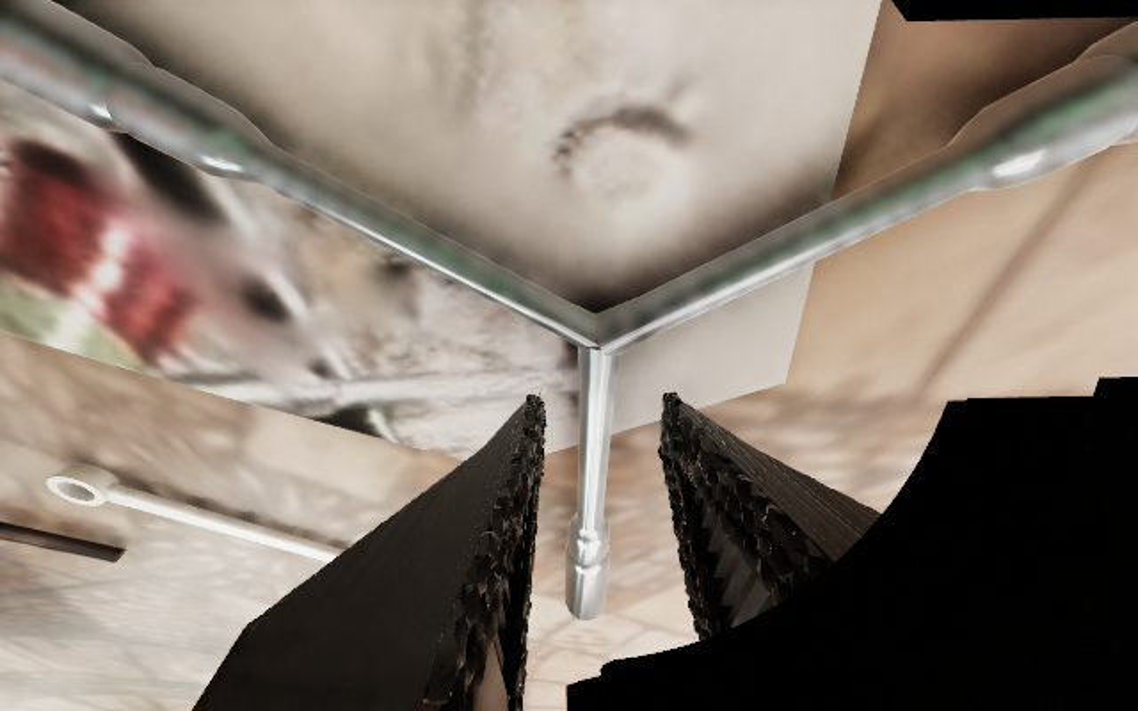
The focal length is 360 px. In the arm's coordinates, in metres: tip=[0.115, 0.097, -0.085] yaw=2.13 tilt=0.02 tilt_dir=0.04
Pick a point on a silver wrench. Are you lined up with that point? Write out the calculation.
Silver wrench: pixel (73, 484)
Where the gripper would land: (600, 404)
Error right in the image: about -0.224 m
Error up in the image: about -0.059 m
Image right, in the arm's axes = (cos(yaw), sin(yaw)) = (cos(2.13), sin(2.13)) = (-0.531, 0.848)
Image up, in the arm's axes = (-sin(yaw), cos(yaw)) = (-0.848, -0.531)
Move = error right * image right + error up * image up = -0.224 * (-0.531, 0.848) + (-0.059) * (-0.848, -0.531) = (0.169, -0.159) m
New position = tip + move = (0.115, 0.097) + (0.169, -0.159) = (0.284, -0.062) m
Length of the move = sqrt(0.169^2 + (-0.159)^2) = 0.232 m
Lined up (within 0.02 m)? 0.232 >= 0.02, so no
